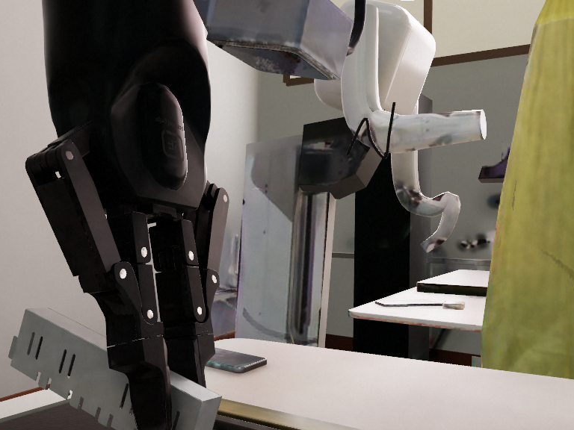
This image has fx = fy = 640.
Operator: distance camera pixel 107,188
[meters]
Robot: 0.273 m.
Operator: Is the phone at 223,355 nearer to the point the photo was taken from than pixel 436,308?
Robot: Yes.
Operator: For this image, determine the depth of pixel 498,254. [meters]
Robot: 1.180 m.
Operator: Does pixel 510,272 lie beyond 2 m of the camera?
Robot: No.
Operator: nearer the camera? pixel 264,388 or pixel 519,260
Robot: Pixel 264,388.
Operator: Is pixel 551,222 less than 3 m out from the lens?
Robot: Yes.
